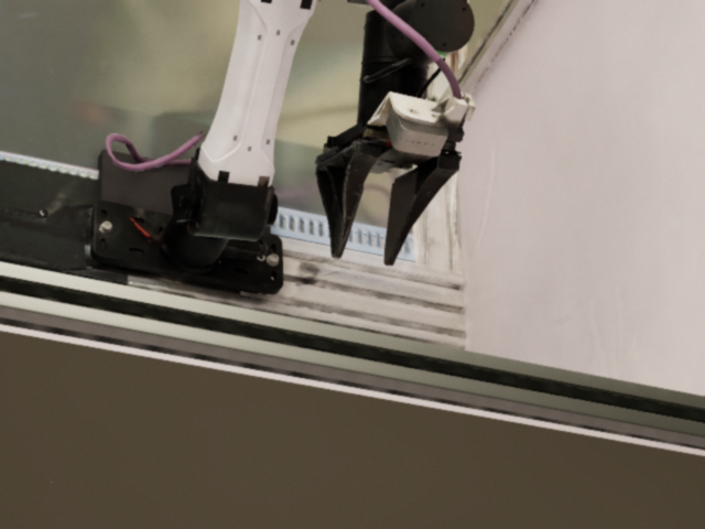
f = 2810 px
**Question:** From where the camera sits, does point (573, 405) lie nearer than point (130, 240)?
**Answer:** yes

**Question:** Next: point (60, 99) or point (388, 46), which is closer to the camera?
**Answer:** point (388, 46)

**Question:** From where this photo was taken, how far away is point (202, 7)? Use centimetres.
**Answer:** 304 cm

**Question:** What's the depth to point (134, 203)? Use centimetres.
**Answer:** 284 cm

